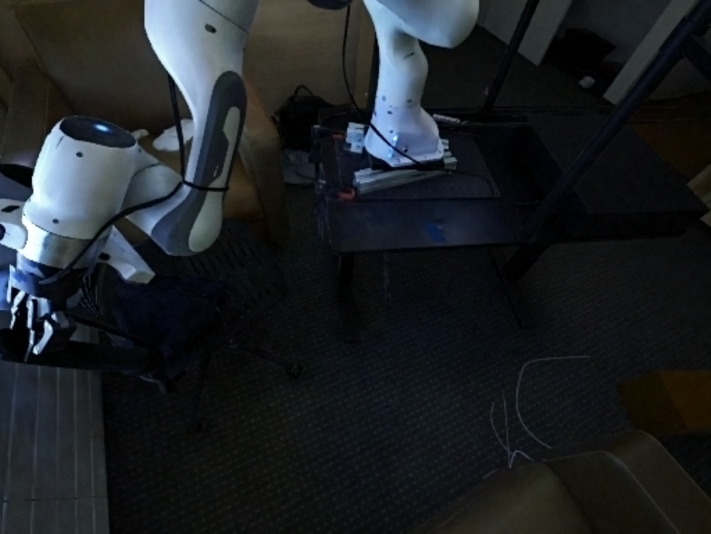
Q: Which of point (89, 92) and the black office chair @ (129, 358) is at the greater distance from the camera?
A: point (89, 92)
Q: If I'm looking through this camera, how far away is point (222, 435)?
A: 1.20m
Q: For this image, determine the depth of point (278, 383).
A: 1.32m
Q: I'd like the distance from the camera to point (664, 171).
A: 0.95m
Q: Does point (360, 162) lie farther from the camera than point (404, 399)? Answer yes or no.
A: no
